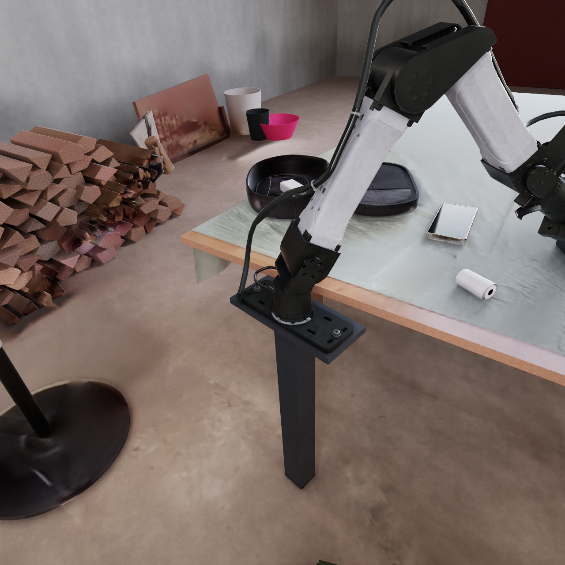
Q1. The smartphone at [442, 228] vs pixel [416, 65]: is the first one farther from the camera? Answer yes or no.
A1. Yes.

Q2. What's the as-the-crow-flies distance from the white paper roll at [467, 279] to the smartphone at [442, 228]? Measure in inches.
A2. 8.2in.

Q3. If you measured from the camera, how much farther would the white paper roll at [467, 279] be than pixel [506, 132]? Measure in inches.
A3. 6.1in.

